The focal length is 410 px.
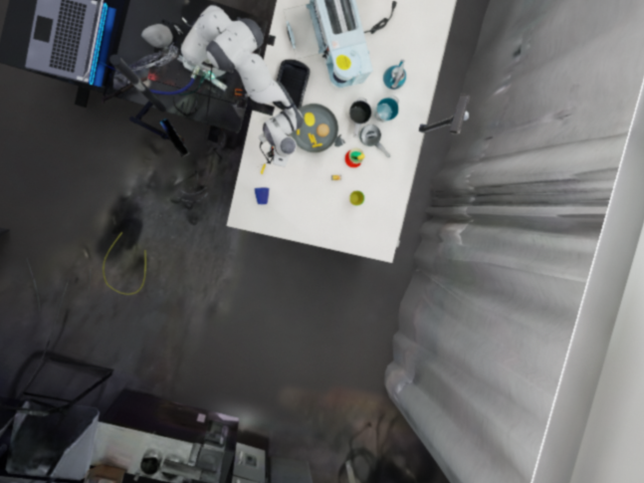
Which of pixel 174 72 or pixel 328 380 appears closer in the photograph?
pixel 174 72

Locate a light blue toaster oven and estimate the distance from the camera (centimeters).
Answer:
(346, 54), 189.7 centimeters

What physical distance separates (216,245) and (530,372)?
2.03 m

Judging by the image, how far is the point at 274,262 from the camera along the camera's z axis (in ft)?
9.49

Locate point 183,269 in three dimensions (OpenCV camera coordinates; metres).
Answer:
(-0.967, 0.194, 2.817)

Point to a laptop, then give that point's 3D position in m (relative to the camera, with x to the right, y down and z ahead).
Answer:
[53,50], at (-1.260, -0.896, 1.863)

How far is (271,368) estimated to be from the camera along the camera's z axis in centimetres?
296.2

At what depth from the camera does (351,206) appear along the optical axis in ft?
7.15

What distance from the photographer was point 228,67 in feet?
4.73

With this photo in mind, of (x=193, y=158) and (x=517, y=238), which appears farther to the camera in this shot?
(x=193, y=158)

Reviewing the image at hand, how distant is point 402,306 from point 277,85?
192.0cm

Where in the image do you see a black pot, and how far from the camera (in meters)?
(356,111), 2.133 meters

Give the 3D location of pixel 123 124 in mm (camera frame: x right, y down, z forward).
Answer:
(-1328, -780, 2679)

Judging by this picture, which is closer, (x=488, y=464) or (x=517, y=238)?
(x=488, y=464)

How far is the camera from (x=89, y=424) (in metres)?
2.33

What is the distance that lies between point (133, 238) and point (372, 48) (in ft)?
6.41

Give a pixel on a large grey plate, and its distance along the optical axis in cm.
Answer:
(320, 119), 210.7 cm

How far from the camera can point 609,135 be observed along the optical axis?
1555 mm

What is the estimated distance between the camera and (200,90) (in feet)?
6.73

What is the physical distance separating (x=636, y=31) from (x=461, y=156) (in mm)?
1223

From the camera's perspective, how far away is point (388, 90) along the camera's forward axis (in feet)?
7.04
